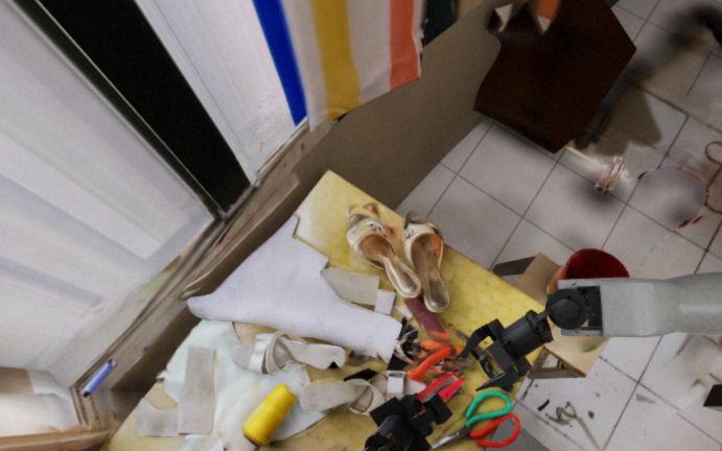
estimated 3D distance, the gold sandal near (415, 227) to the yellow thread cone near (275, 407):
515 millimeters
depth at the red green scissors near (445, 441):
1031 millimeters
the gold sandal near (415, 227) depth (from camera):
1165 millimeters
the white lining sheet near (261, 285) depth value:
1161 millimeters
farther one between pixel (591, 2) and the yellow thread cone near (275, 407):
pixel (591, 2)
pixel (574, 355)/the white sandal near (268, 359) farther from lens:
pixel (574, 355)
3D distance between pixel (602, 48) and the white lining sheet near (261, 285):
1261 millimeters
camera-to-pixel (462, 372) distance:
1057 millimeters
